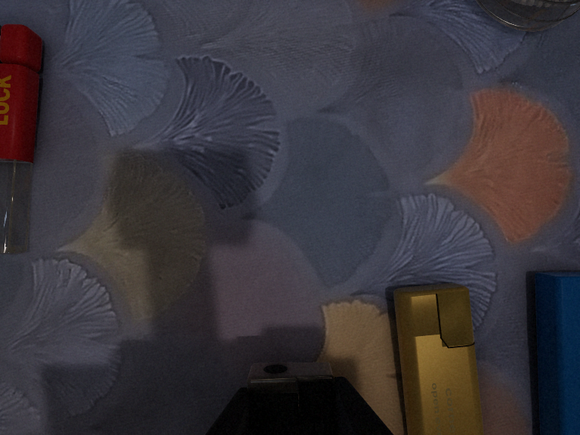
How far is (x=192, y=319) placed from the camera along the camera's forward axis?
0.427 feet

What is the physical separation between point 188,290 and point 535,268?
0.122m

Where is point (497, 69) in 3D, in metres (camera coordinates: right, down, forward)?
(0.074, -0.053, 0.133)

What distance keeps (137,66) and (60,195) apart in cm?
5.3

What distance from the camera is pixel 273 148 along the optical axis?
0.134m

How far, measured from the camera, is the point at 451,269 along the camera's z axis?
0.130m

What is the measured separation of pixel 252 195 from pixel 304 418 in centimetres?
7.2

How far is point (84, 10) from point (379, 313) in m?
0.152

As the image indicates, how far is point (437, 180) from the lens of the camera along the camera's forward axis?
0.431 ft

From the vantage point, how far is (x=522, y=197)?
132 millimetres

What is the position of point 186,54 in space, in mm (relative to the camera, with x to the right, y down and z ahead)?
(-37, -58, 132)

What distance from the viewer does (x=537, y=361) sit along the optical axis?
130 mm

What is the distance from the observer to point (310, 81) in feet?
0.427

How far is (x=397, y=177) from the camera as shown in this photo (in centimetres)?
13.1
